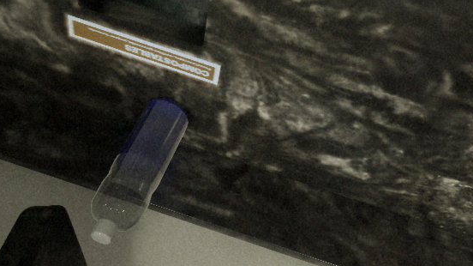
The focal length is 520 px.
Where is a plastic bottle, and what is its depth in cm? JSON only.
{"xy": [152, 150], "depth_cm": 59.6}
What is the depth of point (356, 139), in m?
0.623
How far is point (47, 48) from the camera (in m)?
0.640
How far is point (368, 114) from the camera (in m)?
0.589
